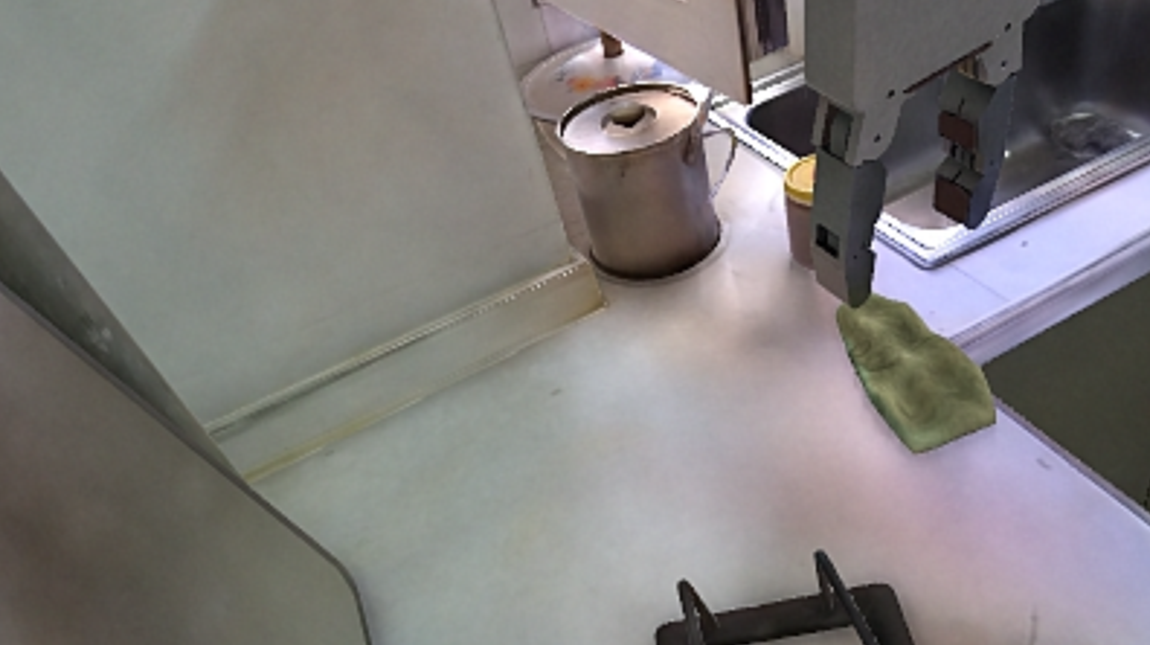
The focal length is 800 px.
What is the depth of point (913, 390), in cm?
58.0
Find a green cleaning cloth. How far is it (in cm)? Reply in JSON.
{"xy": [901, 353], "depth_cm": 61.3}
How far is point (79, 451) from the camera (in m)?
0.350
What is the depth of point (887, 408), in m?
0.575
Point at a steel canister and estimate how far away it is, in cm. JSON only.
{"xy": [660, 178], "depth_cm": 70.4}
